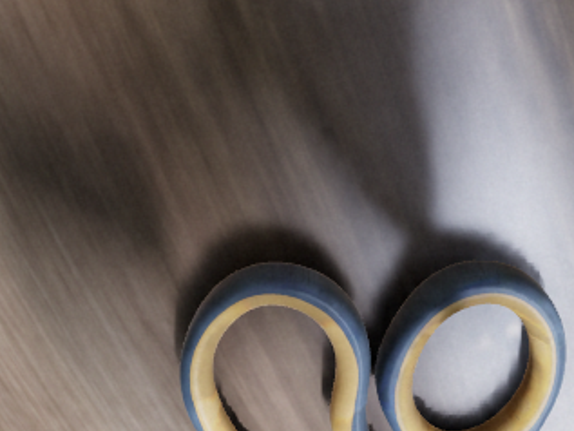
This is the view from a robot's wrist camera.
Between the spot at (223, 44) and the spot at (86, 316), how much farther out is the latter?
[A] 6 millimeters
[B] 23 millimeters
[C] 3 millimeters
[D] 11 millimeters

[B] 23 millimeters

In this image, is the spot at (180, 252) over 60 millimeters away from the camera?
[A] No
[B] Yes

[B] Yes

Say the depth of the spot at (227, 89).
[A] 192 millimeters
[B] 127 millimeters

[B] 127 millimeters

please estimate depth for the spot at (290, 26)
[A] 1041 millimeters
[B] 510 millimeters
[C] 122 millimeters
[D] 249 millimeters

[C] 122 millimeters

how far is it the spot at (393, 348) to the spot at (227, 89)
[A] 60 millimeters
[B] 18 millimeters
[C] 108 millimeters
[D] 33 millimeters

[A] 60 millimeters

